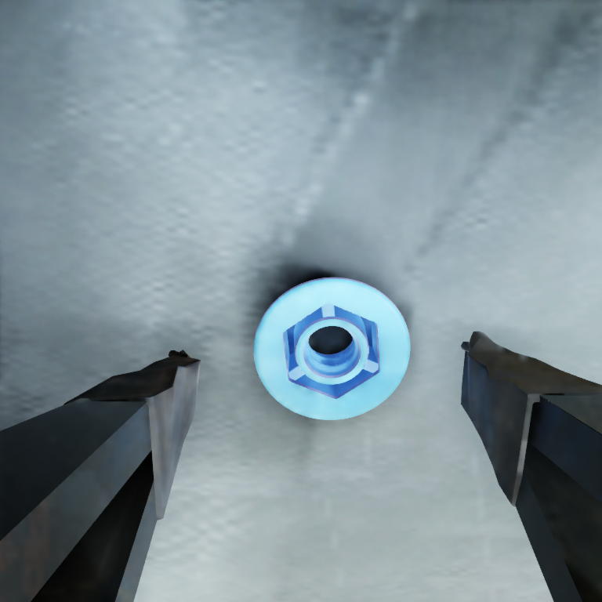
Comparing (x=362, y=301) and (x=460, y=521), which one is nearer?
(x=362, y=301)

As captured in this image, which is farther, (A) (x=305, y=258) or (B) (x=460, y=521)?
(B) (x=460, y=521)

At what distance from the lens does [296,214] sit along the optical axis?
5.37 inches

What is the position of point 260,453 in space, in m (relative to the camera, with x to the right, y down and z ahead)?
(-0.011, 0.040, 0.159)

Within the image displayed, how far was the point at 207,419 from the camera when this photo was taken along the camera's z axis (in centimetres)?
15.5

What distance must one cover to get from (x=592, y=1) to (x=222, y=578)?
169 mm

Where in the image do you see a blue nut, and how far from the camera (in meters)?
[348,392], 0.138 meters

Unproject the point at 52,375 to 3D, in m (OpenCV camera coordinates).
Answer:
(-0.061, 0.018, 0.149)

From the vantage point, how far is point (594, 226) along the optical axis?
0.138 m

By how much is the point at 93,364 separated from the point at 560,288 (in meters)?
0.113

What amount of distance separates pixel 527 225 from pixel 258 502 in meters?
0.099

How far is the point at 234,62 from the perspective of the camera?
0.410ft

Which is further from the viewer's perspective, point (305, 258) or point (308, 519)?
point (308, 519)

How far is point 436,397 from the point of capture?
0.504 feet

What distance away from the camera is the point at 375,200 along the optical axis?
0.136 meters

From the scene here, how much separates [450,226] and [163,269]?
66 millimetres

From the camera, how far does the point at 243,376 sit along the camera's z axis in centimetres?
15.1

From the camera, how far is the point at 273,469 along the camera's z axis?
16.1cm
